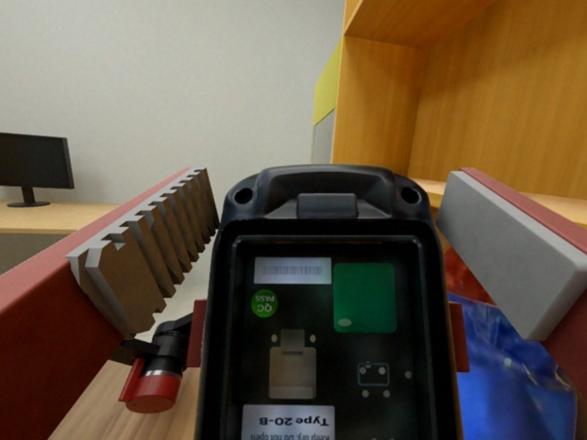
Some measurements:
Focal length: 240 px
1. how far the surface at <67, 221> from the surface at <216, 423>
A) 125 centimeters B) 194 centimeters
B
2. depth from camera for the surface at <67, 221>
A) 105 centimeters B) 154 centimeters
B
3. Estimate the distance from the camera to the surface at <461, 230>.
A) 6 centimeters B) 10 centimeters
A
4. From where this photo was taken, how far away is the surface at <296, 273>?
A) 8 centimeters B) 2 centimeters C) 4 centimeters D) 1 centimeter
A
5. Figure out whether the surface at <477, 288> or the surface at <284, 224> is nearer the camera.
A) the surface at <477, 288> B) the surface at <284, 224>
B
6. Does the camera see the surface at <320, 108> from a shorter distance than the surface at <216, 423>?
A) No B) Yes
A
